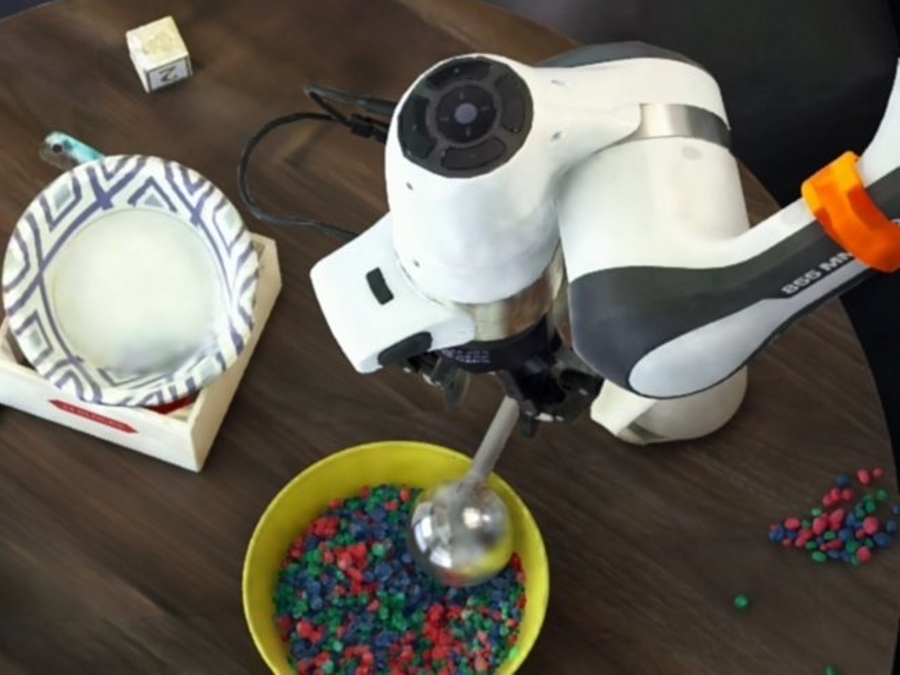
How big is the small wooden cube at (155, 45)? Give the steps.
Physical size ≈ 4.1 cm
Opposite edges: (147, 23), (171, 84)
Apparent size = √((171 - 147)² + (84 - 23)²) = 66 px
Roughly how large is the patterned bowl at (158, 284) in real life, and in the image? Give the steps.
Physical size ≈ 15.1 cm
Opposite edges: (3, 281), (258, 281)
Apparent size = 258 - 3 = 255 px
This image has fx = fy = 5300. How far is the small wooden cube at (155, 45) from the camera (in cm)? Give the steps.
Distance = focal length × physical size / apparent size = 5300 × 4.1 / 66 = 329.2 cm
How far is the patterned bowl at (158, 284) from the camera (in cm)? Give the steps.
Distance = focal length × physical size / apparent size = 5300 × 15.1 / 255 = 313.8 cm
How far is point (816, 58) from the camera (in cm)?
399.8
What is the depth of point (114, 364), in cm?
314.6
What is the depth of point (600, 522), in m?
3.12
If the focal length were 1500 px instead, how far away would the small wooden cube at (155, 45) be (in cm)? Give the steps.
Distance = focal length × physical size / apparent size = 1500 × 4.1 / 66 = 93.2 cm
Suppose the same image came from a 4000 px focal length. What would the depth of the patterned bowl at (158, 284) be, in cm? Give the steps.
Distance = focal length × physical size / apparent size = 4000 × 15.1 / 255 = 236.9 cm
